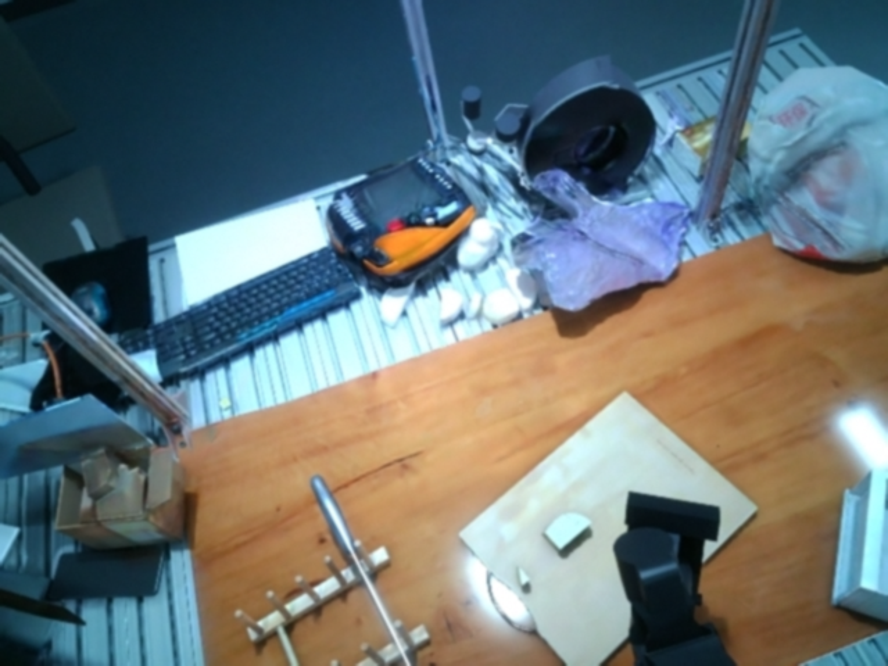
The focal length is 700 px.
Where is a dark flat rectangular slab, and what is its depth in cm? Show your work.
Position in the image: (79, 576)
Edges: (54, 577), (162, 572)
Apparent size = √((162 - 54)² + (577 - 572)²) = 108 px
Actual size ≈ 16.8 cm
Depth = focal length × actual size / apparent size = 700 × 16.8 / 108 = 108.9 cm
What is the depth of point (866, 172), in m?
1.05
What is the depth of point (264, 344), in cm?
121.4
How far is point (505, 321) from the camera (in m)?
1.16
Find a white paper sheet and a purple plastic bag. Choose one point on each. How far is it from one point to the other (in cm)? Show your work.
White paper sheet: at (244, 246), depth ≈ 133.7 cm
Purple plastic bag: at (575, 243), depth ≈ 106.7 cm
Difference across the image ≈ 58.1 cm
Depth difference = 133.7 - 106.7 = 27.0 cm
Total distance = √(difference across the image² + depth difference²) = √(58.1² + 27.0²) = 64.1 cm
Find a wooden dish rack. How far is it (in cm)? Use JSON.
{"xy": [385, 656], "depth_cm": 90.2}
